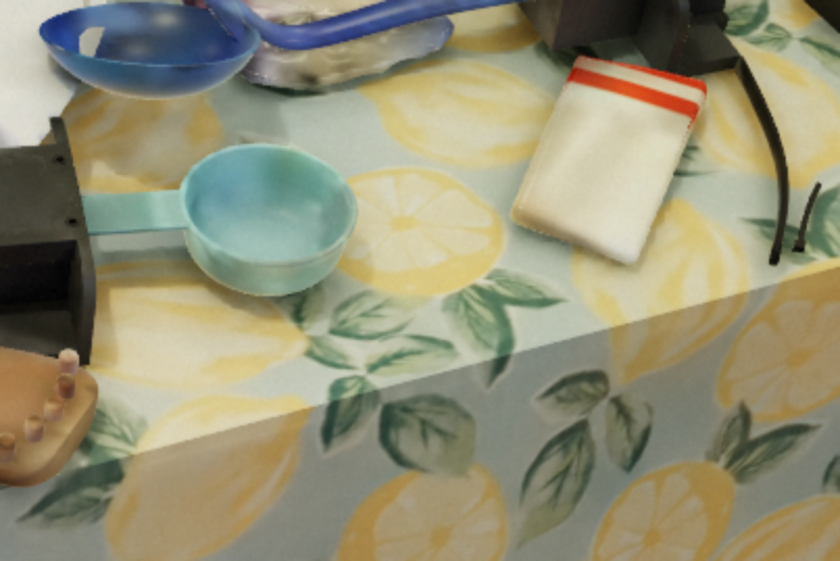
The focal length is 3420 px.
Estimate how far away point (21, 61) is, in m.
1.347
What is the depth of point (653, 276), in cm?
134.1
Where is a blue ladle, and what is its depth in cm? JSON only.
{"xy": [171, 67], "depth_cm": 129.9}
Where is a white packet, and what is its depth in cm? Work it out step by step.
Position in the image: (624, 167)
Endpoints: (546, 125), (671, 178)
Size in the image = √((671 - 546)² + (178 - 125)²) = 136 px
Physical size ≈ 5.4 cm
Distance from the camera = focal length · physical size / size in the image = 3420 · 5.4 / 136 = 135.8 cm
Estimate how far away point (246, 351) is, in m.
1.294
